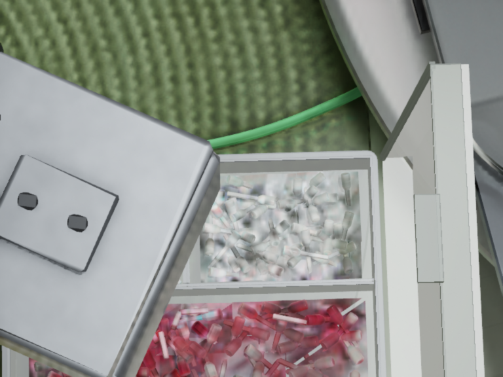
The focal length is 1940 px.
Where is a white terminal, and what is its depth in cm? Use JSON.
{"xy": [295, 254], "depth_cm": 57.0}
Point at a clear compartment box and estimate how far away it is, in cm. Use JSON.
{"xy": [439, 233], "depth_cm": 44.1}
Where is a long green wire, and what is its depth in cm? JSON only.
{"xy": [341, 100], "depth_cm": 58.9}
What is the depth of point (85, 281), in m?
0.283
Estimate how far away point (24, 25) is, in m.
0.597
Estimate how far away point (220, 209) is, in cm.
57.3
